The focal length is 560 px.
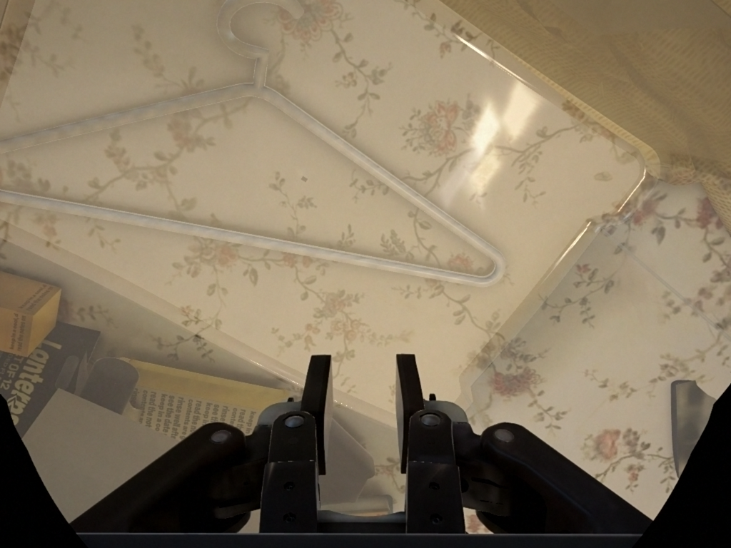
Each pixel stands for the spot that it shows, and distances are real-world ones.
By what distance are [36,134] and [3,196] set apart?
5.6 centimetres

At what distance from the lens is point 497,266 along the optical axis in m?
0.436

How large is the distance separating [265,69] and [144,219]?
0.466 feet

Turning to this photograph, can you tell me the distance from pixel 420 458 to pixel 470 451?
18 millimetres

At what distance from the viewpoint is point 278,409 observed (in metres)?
0.162

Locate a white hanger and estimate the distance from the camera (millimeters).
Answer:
[305,119], 382 millimeters

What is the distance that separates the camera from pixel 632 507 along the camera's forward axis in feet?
0.386

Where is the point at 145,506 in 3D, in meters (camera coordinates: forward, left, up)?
(0.118, 0.047, -0.050)

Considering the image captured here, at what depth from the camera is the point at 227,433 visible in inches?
5.61

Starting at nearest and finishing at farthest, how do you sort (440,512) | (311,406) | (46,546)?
(46,546) < (440,512) < (311,406)

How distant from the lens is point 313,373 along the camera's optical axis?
0.176m

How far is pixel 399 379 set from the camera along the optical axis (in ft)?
0.570

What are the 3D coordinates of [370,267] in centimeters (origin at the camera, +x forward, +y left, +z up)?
(43.4, -0.4, 0.5)

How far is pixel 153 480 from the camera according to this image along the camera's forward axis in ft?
0.415

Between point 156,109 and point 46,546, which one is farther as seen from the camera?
point 156,109

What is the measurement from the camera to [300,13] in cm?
33.8

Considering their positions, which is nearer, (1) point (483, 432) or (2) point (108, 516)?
(2) point (108, 516)

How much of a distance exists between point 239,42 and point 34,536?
0.378 meters
